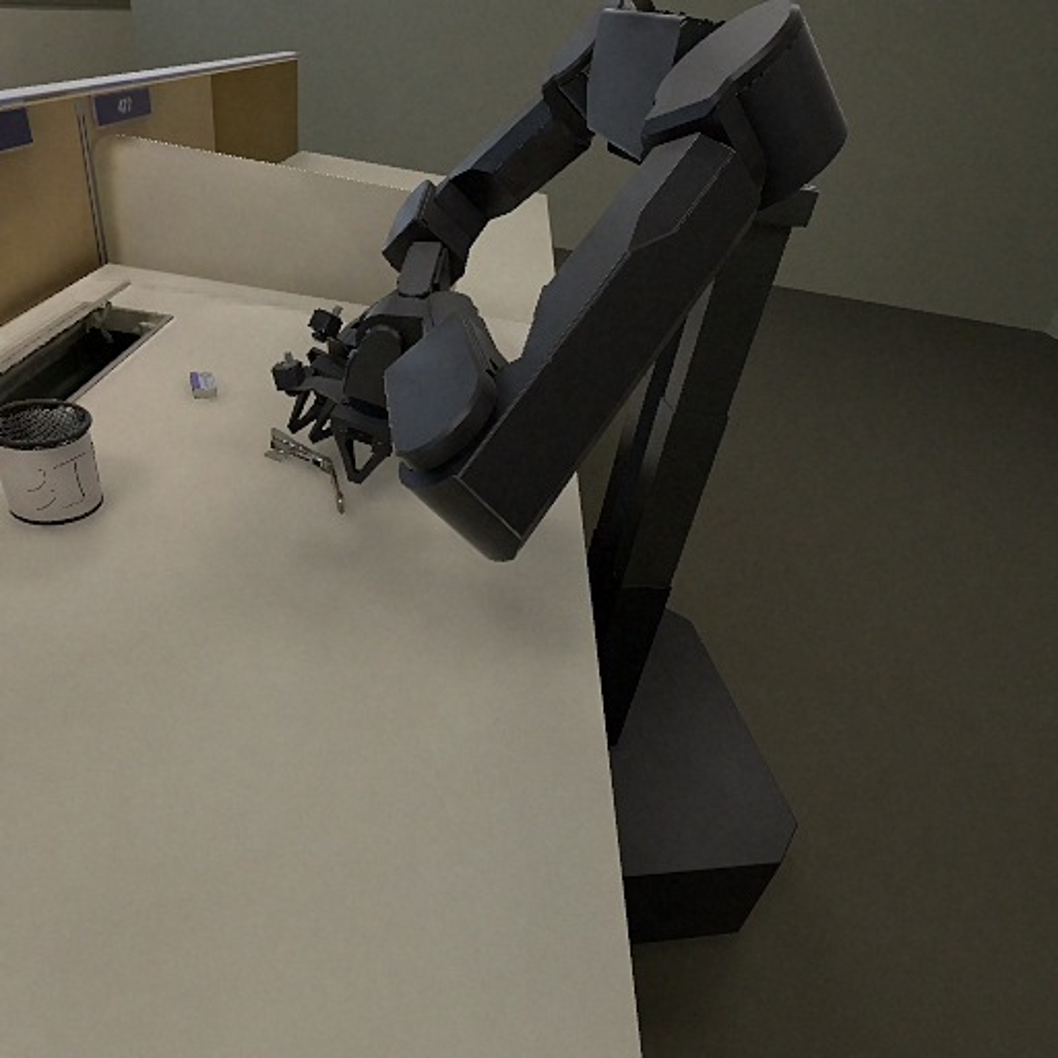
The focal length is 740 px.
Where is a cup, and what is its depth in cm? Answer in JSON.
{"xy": [38, 494], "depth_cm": 70.7}
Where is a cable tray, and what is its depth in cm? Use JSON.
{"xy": [52, 333], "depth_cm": 95.5}
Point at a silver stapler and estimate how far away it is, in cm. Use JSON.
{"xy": [286, 447], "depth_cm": 89.9}
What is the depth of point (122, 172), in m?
1.257
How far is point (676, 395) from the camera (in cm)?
90.4
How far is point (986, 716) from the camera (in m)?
1.863
